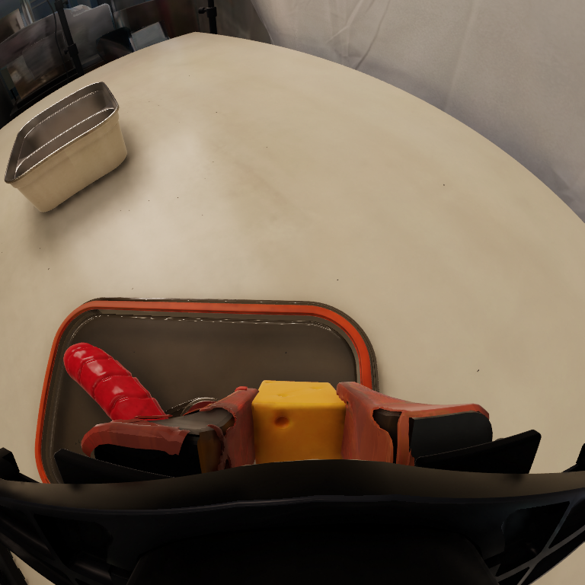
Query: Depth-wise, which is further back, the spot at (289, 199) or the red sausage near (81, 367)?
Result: spot at (289, 199)
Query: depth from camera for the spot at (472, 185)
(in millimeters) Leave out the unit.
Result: 257
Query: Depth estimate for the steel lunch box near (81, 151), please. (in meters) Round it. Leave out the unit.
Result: 0.21
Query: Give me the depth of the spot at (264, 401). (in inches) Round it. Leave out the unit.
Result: 4
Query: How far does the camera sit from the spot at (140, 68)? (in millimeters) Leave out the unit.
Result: 470
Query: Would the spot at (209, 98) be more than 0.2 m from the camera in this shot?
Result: yes
